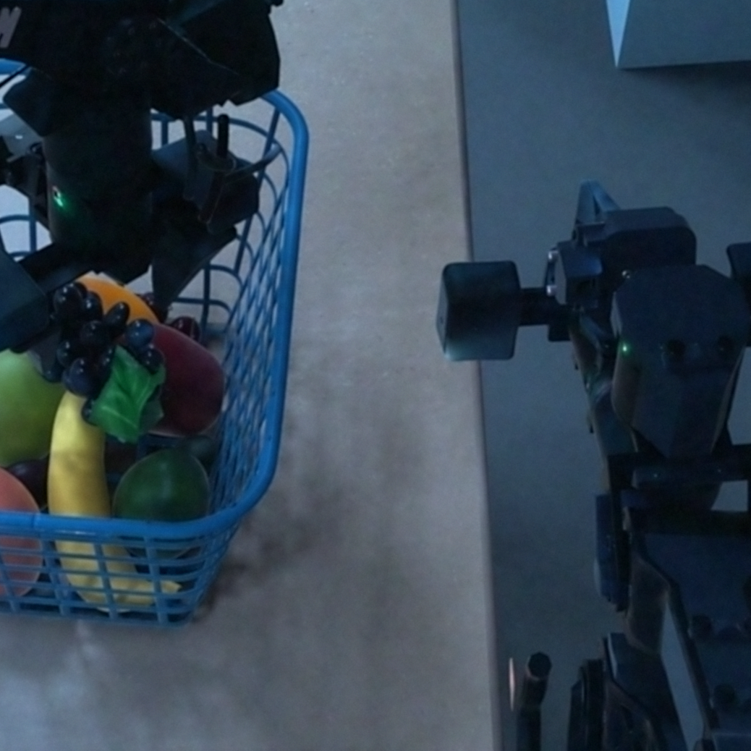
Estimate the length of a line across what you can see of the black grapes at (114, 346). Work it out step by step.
True span ~ 6.4 cm
Opposite edges: (68, 391), (144, 318)
Span in the image = sqrt((144 - 68)**2 + (391 - 318)**2) = 105 px
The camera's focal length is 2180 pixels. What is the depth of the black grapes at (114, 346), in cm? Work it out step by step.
Depth = focal length * true span / span in the image = 2180 * 6.4 / 105 = 132.9 cm
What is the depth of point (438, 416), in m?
1.393
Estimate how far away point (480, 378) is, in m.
1.417
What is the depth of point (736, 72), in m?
2.994
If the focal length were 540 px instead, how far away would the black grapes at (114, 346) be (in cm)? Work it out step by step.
Depth = focal length * true span / span in the image = 540 * 6.4 / 105 = 32.9 cm
